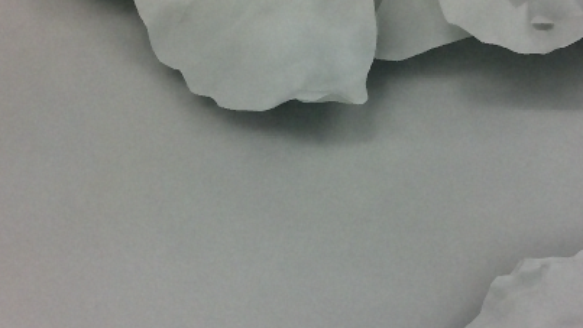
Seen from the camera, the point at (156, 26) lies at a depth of twenty-six inches.
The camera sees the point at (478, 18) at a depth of twenty-five inches.
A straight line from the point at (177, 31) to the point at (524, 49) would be three inches long.
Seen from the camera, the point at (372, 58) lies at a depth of twenty-five inches.
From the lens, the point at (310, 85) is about twenty-five inches away.
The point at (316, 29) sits twenty-six inches from the camera.
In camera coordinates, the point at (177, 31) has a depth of twenty-six inches.
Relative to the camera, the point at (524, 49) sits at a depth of twenty-five inches.
